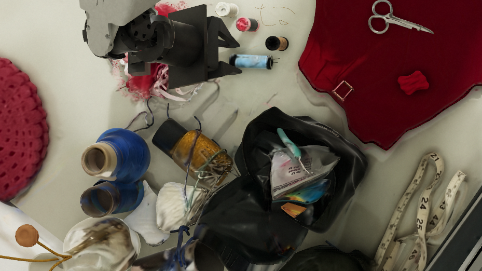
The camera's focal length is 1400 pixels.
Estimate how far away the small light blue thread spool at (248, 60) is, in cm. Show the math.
True size: about 6.6 cm
Opposite edges: (229, 60), (278, 62)
Size in pixels = sqrt((278 - 229)^2 + (62 - 60)^2) = 49 px
Distance = focal length * true size / size in pixels = 1400 * 6.6 / 49 = 188.6 cm
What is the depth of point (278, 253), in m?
1.794
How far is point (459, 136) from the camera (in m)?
1.828
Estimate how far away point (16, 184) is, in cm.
197.9
